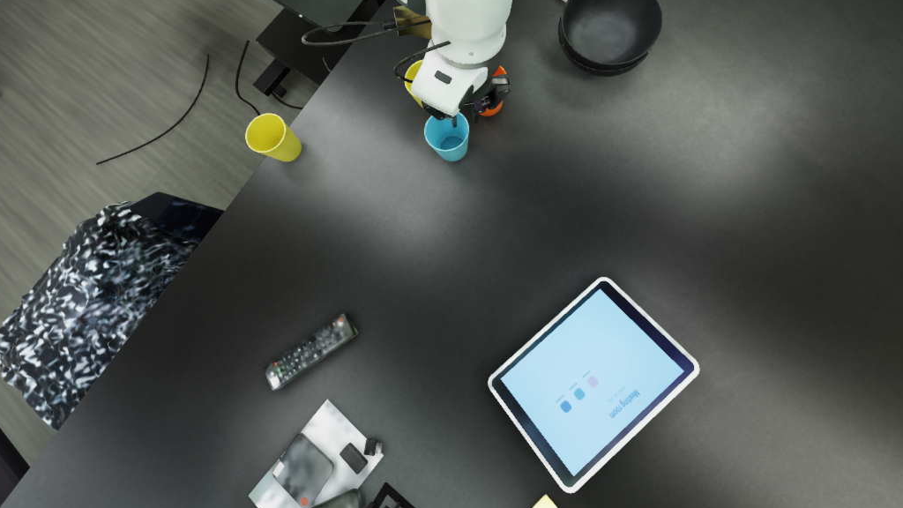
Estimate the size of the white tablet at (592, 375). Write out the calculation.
Physical size: about 26.0 cm
Opposite edges: (526, 440), (652, 319)
Size in pixels = sqrt((652 - 526)^2 + (440 - 319)^2) = 175 px
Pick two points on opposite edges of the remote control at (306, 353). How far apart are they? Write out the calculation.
Physical size: about 17.0 cm
Opposite edges: (268, 380), (352, 322)
Size in pixels = sqrt((352 - 268)^2 + (380 - 322)^2) = 102 px
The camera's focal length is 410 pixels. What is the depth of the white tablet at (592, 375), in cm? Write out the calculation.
Distance from the camera = focal length * physical size / size in pixels = 410 * 26.0 / 175 = 60.9 cm
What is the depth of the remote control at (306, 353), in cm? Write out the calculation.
Distance from the camera = focal length * physical size / size in pixels = 410 * 17.0 / 102 = 68.3 cm
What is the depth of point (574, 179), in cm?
74.4
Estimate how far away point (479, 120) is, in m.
0.80
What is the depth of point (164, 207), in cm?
89.0
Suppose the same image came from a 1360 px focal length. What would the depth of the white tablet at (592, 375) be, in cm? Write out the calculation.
Distance from the camera = focal length * physical size / size in pixels = 1360 * 26.0 / 175 = 202.1 cm
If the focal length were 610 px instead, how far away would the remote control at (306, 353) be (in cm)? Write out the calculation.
Distance from the camera = focal length * physical size / size in pixels = 610 * 17.0 / 102 = 101.7 cm
